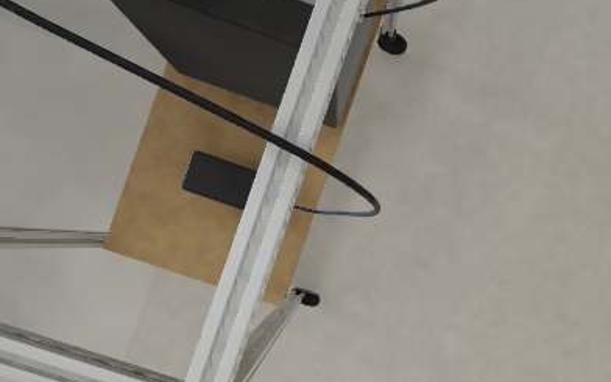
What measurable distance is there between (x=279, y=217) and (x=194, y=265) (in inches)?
22.53

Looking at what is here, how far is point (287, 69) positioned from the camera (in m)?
0.59

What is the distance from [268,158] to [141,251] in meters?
0.60

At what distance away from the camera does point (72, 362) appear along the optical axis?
0.906ft

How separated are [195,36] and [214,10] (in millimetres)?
94

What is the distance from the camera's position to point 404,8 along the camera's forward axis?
1.537 feet

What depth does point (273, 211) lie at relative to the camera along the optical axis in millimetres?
257

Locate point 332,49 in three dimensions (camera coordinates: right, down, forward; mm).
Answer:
(14, -68, 263)

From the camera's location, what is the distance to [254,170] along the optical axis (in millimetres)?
773

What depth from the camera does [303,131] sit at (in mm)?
260

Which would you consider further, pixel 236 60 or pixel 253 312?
pixel 236 60

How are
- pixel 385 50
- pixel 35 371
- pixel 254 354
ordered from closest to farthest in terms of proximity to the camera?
pixel 35 371 < pixel 254 354 < pixel 385 50

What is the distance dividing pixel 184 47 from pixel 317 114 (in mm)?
452

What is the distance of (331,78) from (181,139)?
1.937ft

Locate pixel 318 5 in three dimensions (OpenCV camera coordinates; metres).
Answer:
(0.008, -0.088, 0.266)

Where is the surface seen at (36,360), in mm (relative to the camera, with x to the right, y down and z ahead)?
(-135, 87, 278)

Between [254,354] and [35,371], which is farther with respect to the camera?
[254,354]

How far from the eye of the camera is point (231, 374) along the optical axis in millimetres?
251

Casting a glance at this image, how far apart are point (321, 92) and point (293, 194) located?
2.00 inches

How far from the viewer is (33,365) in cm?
28.3

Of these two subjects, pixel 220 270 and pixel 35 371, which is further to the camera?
pixel 220 270

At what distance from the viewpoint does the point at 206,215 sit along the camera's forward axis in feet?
2.64

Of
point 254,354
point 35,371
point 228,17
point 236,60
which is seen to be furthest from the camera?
point 236,60
